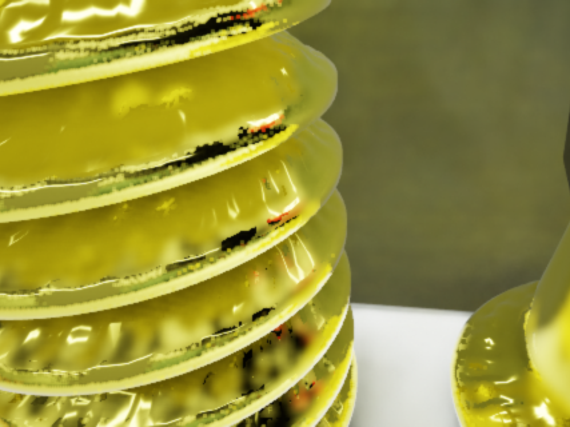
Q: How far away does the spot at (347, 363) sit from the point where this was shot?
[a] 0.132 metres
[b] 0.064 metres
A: [a] 0.132 metres
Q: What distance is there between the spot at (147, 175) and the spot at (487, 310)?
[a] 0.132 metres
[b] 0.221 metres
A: [a] 0.132 metres
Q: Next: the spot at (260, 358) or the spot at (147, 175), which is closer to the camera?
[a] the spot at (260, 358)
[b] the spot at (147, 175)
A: [b] the spot at (147, 175)
